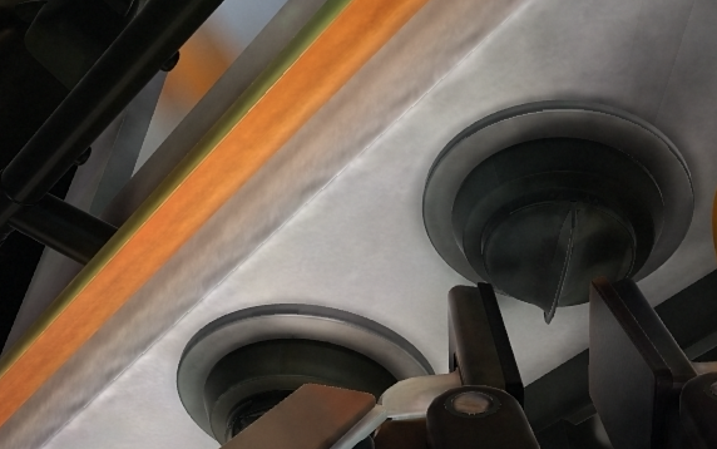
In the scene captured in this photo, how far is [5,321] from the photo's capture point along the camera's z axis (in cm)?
68.5

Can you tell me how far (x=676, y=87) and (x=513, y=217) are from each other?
0.035 m

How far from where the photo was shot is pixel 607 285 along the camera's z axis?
165mm

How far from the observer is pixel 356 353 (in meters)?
0.225

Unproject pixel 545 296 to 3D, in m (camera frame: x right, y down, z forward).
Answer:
(0.034, 0.013, 0.188)

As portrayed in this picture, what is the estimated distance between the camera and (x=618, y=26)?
166mm

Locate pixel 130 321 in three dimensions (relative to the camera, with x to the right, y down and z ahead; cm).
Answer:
(-5.3, 2.3, 24.6)

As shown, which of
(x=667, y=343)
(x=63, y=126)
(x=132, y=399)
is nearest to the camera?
(x=667, y=343)

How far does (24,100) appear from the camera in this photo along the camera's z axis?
0.774m

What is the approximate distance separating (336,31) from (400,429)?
0.083 m

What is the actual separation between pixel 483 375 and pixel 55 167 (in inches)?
7.78

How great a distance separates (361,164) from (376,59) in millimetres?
19

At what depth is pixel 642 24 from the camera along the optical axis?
0.165 meters

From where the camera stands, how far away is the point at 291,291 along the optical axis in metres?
0.219

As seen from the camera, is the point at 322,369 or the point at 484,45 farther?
the point at 322,369

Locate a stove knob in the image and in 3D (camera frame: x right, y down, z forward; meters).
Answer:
[591,192], at (0.040, -0.005, 0.178)

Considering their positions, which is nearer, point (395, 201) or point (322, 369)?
point (395, 201)

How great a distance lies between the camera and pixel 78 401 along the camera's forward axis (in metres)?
0.260
